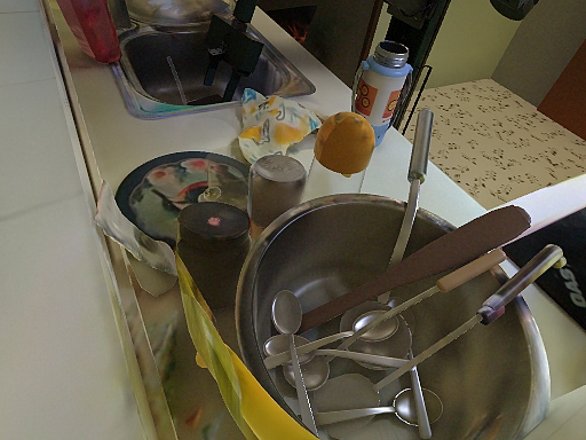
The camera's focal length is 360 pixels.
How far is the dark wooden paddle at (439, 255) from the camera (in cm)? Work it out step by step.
Physical size: about 26.3 cm
Edges: (299, 326), (527, 212)
Size in the image = sqrt((527 - 299)^2 + (326 - 212)^2) = 255 px
Distance = focal length * physical size / size in the image = 360 * 26.3 / 255 = 37.1 cm
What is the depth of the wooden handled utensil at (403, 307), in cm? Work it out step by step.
Physical size: about 17.5 cm
Edges: (348, 338), (504, 252)
Size in the image = sqrt((504 - 348)^2 + (338 - 252)^2) = 178 px
Distance = focal length * physical size / size in the image = 360 * 17.5 / 178 = 35.4 cm
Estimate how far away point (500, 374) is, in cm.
33.2
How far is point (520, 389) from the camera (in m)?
0.300
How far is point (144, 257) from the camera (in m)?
0.360
